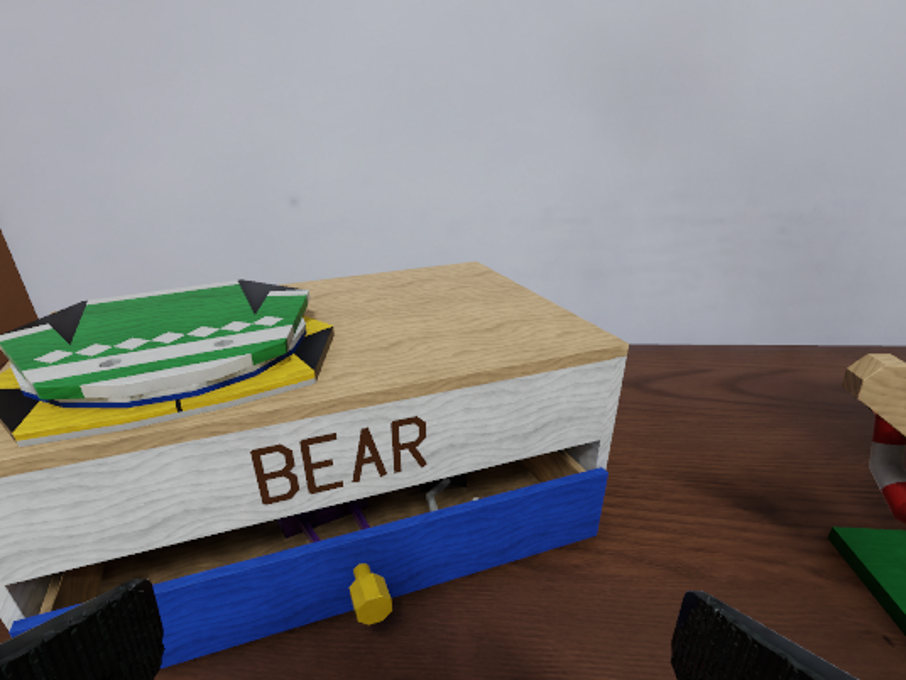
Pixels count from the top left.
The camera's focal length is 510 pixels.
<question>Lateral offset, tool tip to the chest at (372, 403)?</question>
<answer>left: 25 mm</answer>
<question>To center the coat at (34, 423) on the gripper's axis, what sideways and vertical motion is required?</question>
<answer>left: 157 mm and down: 16 mm</answer>
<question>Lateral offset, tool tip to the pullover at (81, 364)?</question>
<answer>left: 152 mm</answer>
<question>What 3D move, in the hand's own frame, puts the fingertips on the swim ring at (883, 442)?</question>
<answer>right: 232 mm, down: 49 mm and forward: 165 mm</answer>
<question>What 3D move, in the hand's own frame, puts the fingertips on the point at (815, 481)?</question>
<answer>right: 289 mm, down: 131 mm and forward: 263 mm</answer>
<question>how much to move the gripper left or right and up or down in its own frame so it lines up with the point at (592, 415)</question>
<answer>right: 93 mm and down: 48 mm</answer>
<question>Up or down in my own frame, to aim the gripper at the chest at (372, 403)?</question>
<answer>down</answer>
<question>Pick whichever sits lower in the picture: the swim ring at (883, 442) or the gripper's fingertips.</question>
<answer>the gripper's fingertips</answer>
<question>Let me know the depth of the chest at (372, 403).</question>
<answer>about 237 mm</answer>
